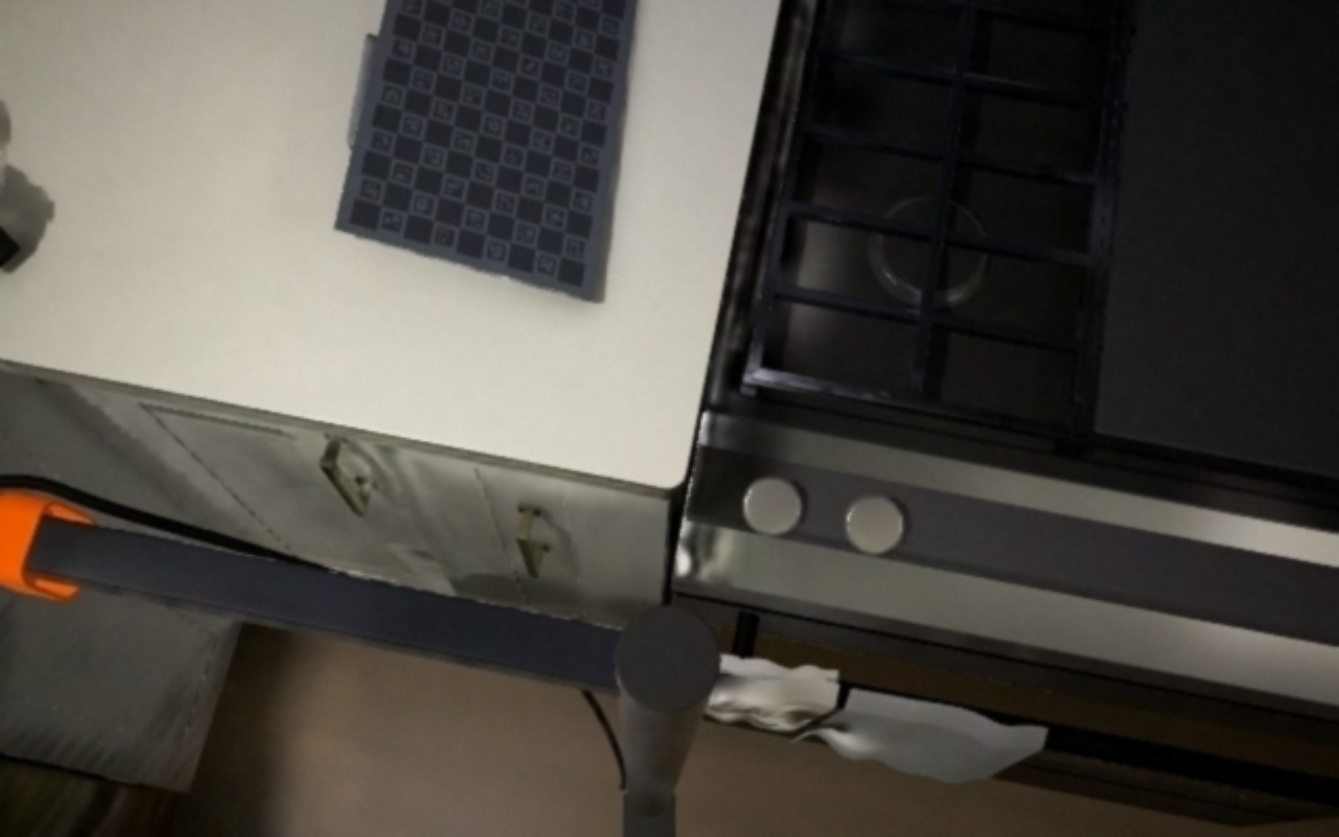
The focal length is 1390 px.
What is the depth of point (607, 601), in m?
1.541
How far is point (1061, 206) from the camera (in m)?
1.062
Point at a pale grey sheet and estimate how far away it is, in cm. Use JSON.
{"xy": [892, 720], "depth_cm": 107.6}
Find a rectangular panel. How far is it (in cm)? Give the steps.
Location: (429, 141)
Edges: (351, 111), (615, 151)
Apparent size = √((615 - 351)² + (151 - 111)²) = 267 px
True size ≈ 19.6 cm
Depth = focal length · true size / apparent size = 1390 · 19.6 / 267 = 102.0 cm
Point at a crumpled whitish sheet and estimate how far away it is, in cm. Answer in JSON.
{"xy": [808, 693], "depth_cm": 104.6}
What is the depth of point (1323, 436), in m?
0.969
